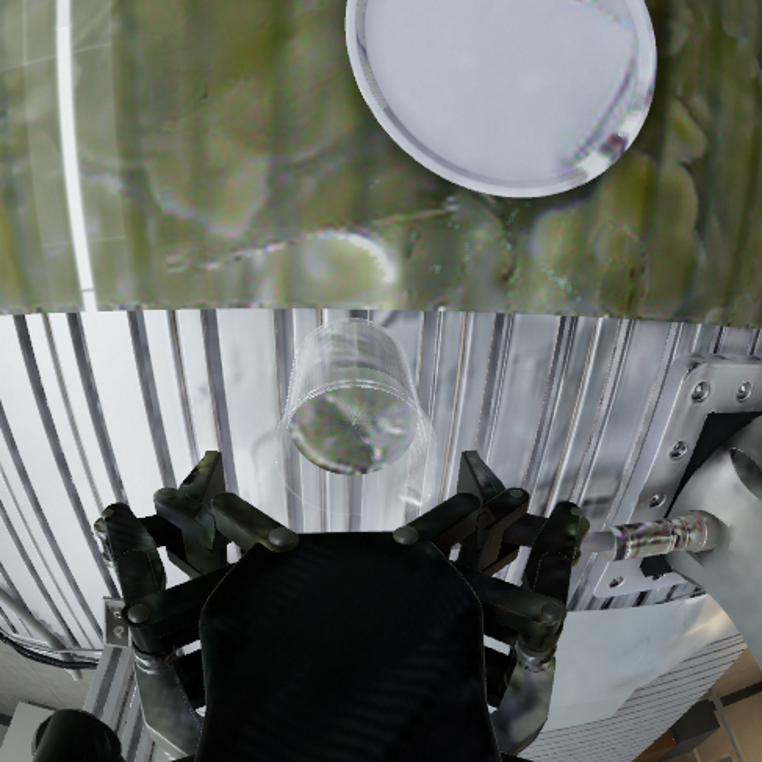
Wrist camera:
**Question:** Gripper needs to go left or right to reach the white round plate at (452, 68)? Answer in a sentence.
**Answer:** With the gripper as reference, the white round plate at (452, 68) sits to the right.

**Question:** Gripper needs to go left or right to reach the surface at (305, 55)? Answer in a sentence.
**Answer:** With the gripper as reference, the surface at (305, 55) sits to the left.

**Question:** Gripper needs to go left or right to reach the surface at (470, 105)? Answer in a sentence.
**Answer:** With the gripper as reference, the surface at (470, 105) sits to the right.

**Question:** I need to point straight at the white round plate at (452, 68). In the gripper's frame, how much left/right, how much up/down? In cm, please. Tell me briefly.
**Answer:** Move 5.0 cm to the right and 16.9 cm up.

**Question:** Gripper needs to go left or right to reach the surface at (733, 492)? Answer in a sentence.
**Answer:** With the gripper as reference, the surface at (733, 492) sits to the right.

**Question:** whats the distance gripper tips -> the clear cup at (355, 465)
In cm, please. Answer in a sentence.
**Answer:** Right now, the clear cup at (355, 465) is 2.2 cm from the gripper tips.

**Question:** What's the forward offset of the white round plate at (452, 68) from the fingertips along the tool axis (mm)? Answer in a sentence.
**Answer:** The approach-axis offset between the TCP and the white round plate at (452, 68) is 34 mm.

